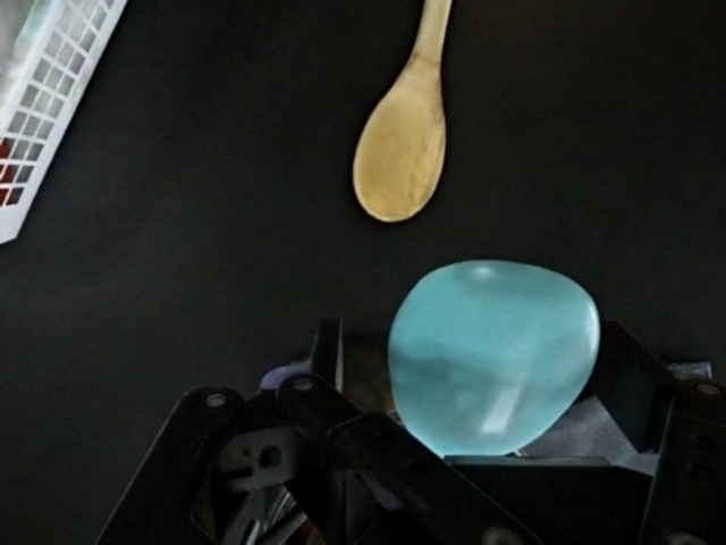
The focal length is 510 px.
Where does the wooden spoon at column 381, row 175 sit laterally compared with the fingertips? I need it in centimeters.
2.1 centimetres left
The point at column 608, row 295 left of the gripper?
nope
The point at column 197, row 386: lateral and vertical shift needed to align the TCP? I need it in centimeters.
15.0 centimetres left; 11.9 centimetres down
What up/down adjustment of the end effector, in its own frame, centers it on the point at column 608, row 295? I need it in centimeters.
8.1 centimetres down
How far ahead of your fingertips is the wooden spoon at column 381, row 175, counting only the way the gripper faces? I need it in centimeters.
20.6 centimetres
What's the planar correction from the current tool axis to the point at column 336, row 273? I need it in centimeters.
5.3 centimetres left; 4.7 centimetres down
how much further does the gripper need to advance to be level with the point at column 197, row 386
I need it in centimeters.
15.7 centimetres
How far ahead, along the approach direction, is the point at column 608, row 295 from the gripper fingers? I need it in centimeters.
23.7 centimetres
